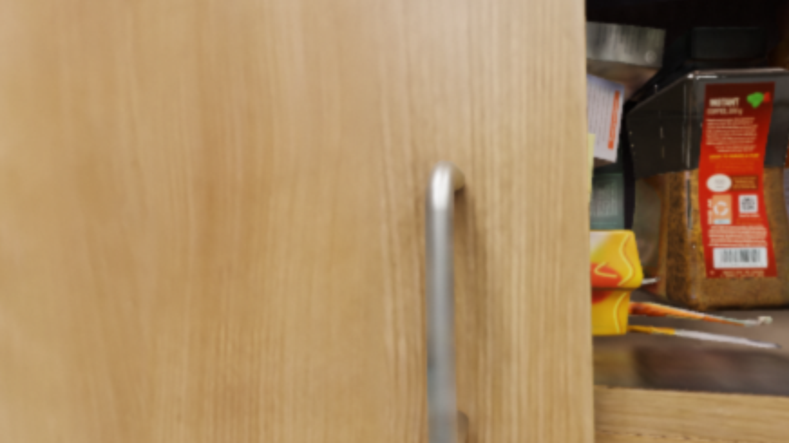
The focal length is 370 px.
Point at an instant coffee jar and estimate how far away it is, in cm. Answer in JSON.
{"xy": [742, 134], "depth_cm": 29.0}
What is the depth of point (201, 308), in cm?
16.9
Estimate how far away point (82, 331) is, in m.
0.180
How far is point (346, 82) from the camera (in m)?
0.157
